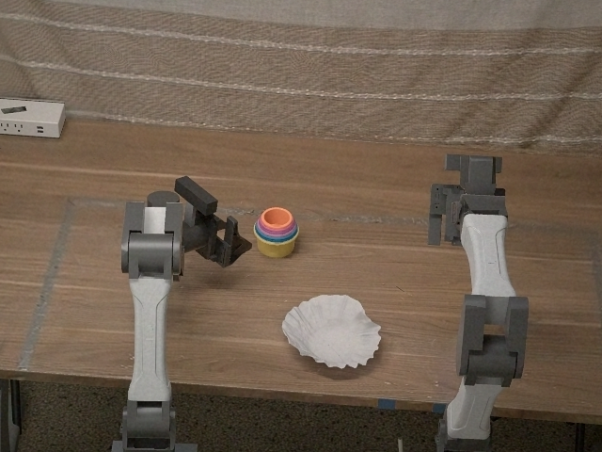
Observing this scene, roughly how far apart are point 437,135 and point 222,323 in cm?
71.7

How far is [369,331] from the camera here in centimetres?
259.7

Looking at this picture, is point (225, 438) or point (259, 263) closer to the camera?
point (259, 263)

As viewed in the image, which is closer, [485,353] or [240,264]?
[485,353]

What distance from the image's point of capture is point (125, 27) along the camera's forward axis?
2940mm

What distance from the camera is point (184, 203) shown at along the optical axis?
9.467 ft

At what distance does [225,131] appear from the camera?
3092 millimetres

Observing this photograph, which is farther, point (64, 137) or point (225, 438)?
point (225, 438)

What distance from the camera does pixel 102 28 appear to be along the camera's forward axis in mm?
2942

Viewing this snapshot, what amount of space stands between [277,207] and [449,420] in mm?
668

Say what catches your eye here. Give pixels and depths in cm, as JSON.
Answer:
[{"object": "white box", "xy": [30, 121], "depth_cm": 300.3}, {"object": "orange cup", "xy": [278, 219], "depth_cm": 278.4}, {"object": "white coffee filter", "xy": [315, 321], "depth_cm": 263.1}]

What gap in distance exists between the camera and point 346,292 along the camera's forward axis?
271.1 centimetres

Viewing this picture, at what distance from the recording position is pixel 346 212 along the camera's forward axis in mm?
2887

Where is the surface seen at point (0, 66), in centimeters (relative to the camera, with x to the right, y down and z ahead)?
(-62.3, -33.0, 301.4)

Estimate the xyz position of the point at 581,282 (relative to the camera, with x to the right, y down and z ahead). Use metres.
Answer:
(0.532, 0.108, 2.758)

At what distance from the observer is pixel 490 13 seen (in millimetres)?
2882

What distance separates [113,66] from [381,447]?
1.200m

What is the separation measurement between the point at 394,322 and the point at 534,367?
26.6 centimetres
